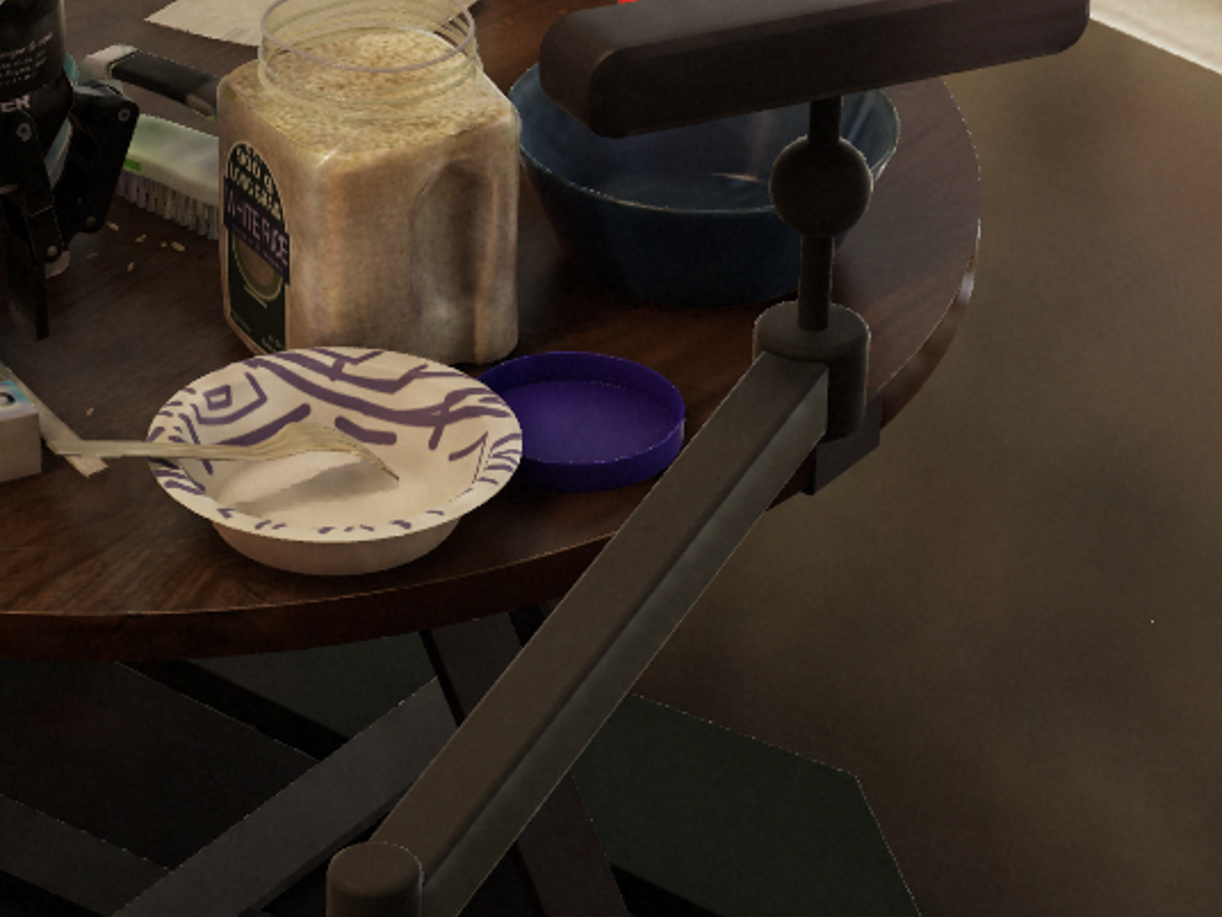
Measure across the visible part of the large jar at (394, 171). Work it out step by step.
Real span ≈ 12.6 cm
Opposite edges: (218, 171), (519, 171)
Apparent span = 519 - 218 = 301 px
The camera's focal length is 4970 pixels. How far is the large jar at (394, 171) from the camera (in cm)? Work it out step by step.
Depth = focal length · real span / apparent span = 4970 · 12.6 / 301 = 208.0 cm
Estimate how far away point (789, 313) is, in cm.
154.7
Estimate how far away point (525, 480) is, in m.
2.028
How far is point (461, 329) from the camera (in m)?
2.100
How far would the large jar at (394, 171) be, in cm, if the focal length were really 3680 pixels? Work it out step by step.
Depth = focal length · real span / apparent span = 3680 · 12.6 / 301 = 154.0 cm
